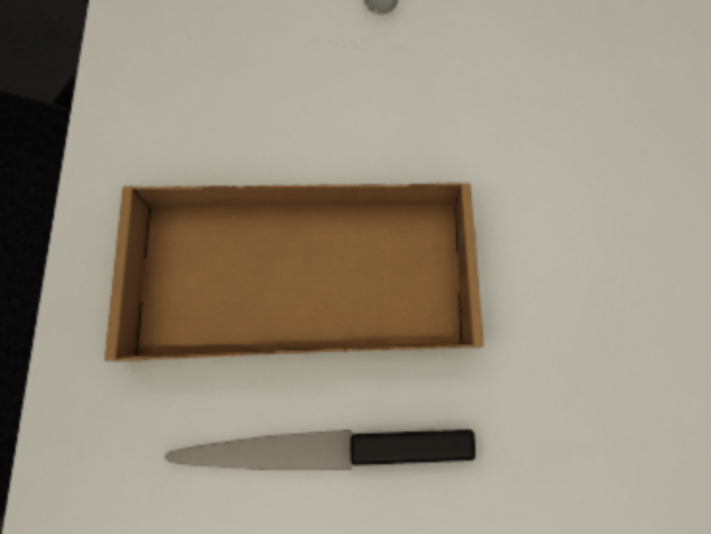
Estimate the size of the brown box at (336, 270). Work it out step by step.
Real size ≈ 25.1 cm
Edge pixels: (114, 273), (477, 269)
Apparent size = √((477 − 114)² + (273 − 269)²) = 363 px
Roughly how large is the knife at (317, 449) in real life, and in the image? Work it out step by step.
Real size ≈ 21.1 cm
Edge pixels: (176, 449), (474, 449)
Apparent size = 474 − 176 = 298 px
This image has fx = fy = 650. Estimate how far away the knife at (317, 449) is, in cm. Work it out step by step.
Depth = focal length × real size / apparent size = 650 × 21.1 / 298 = 46.0 cm
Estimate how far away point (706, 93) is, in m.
0.57
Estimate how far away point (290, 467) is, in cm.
46.3
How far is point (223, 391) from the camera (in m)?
0.47
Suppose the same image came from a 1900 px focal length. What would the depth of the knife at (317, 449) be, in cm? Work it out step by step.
Depth = focal length × real size / apparent size = 1900 × 21.1 / 298 = 134.5 cm
